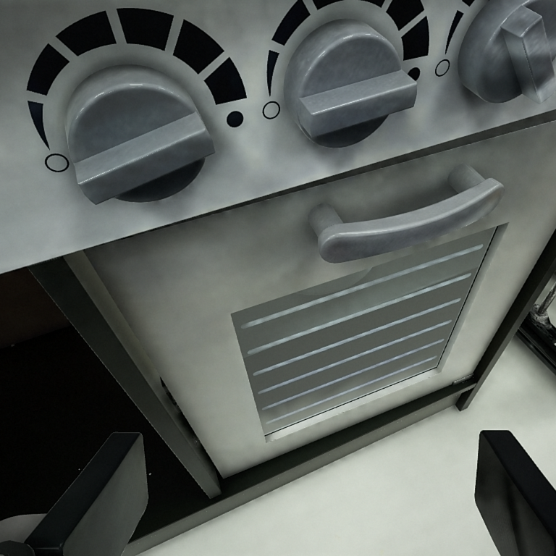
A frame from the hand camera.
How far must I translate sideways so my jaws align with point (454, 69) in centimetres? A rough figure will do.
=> 6 centimetres to the right.
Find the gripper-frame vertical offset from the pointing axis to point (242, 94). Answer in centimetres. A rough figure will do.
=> 10 centimetres up.
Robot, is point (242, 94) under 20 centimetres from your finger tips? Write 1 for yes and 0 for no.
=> 1
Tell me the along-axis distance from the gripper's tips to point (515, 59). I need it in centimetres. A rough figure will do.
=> Around 6 centimetres.
